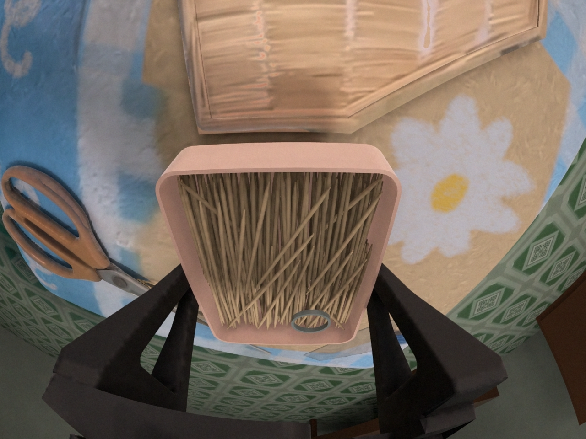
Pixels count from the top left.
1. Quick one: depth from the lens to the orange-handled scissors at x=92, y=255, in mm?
about 168 millimeters
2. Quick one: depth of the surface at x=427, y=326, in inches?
about 2.7 inches
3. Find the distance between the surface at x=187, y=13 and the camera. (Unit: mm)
about 86 millimeters
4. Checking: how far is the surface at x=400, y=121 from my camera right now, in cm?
about 12.7 centimeters
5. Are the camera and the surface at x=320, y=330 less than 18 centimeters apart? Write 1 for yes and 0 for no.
1
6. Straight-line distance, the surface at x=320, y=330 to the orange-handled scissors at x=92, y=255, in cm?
about 17.4 centimeters
